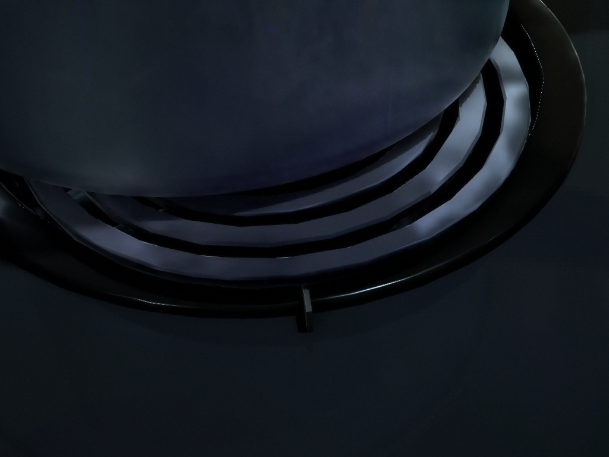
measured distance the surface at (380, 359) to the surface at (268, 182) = 5.2 centimetres
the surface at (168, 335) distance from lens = 30.5 centimetres
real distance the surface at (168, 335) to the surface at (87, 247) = 3.4 centimetres
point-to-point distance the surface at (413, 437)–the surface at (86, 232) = 9.6 centimetres
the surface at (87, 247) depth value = 32.2 centimetres
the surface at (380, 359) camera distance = 29.9 centimetres
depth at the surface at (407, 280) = 31.3 centimetres
